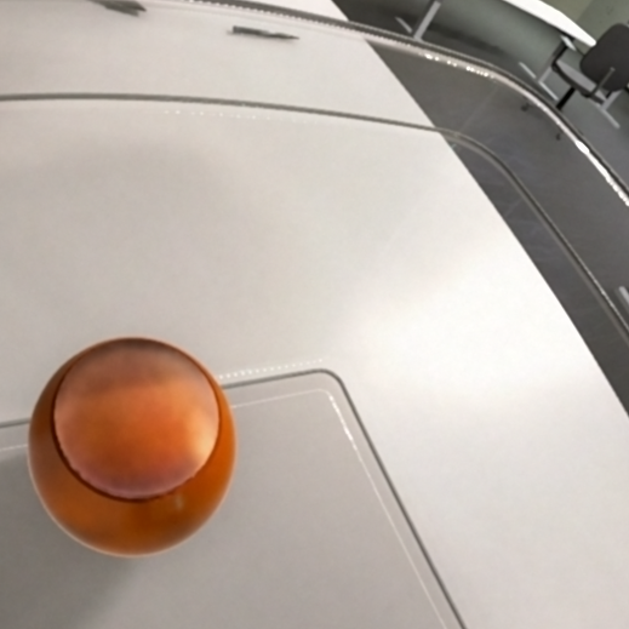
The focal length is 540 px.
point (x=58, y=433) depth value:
103 millimeters.
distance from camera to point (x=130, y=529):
103 millimeters.
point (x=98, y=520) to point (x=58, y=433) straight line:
20 millimeters.
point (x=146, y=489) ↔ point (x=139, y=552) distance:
19 millimeters.
